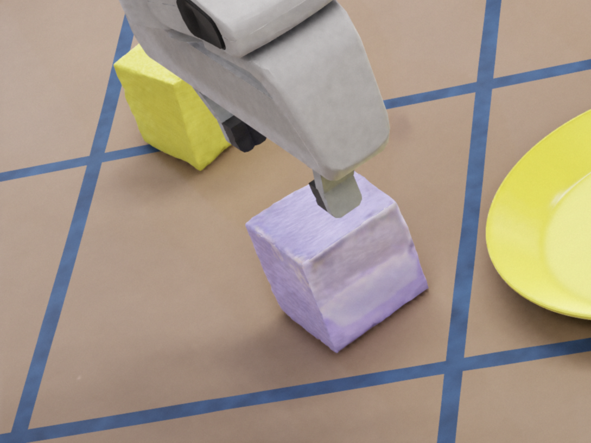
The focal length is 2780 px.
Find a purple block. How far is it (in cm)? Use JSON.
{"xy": [351, 254], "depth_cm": 138.0}
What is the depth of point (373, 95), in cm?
126.4
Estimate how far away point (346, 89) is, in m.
1.257
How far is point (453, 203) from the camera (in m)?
1.471
